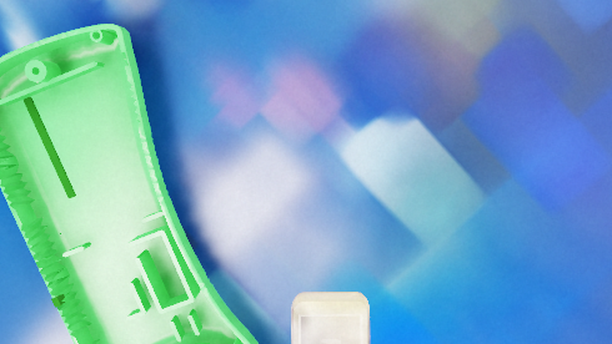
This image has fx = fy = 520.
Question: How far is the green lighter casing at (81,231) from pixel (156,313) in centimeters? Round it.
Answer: 3cm.

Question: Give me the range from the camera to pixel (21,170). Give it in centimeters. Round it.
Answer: 13cm.

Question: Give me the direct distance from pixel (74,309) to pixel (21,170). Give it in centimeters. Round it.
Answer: 4cm.

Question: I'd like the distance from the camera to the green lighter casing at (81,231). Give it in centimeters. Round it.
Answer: 13cm.

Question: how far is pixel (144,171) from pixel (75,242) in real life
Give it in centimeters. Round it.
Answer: 3cm.

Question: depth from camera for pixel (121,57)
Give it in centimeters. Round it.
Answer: 13cm.

